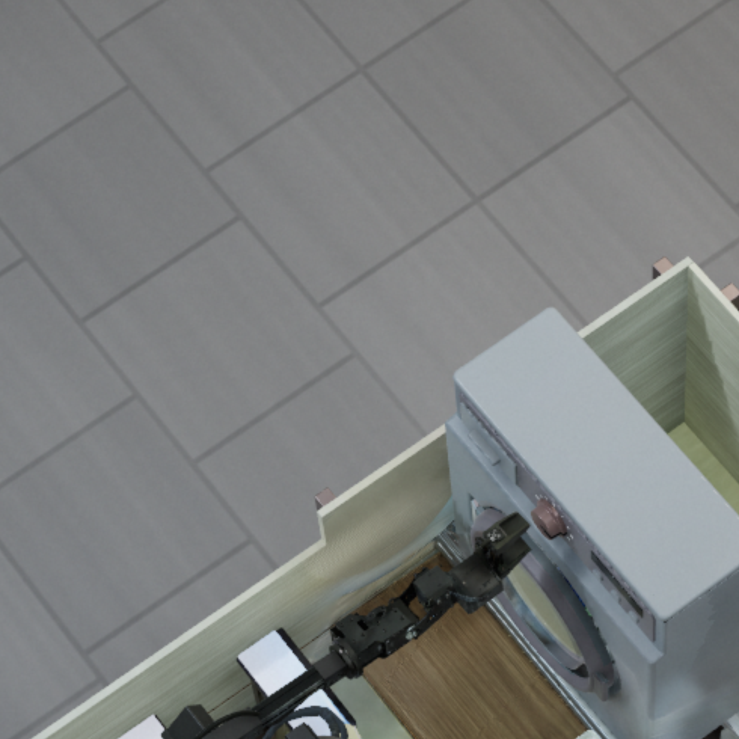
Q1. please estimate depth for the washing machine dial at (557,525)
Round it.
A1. 13 ft

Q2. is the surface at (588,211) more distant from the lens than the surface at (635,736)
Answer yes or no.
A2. Yes

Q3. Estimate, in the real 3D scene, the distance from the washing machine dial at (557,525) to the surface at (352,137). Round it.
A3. 6 ft

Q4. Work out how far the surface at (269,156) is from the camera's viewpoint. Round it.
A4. 19 ft

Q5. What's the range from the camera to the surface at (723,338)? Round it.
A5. 14 ft

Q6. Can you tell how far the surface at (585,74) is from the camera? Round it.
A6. 19 ft

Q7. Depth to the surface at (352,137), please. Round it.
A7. 19 ft

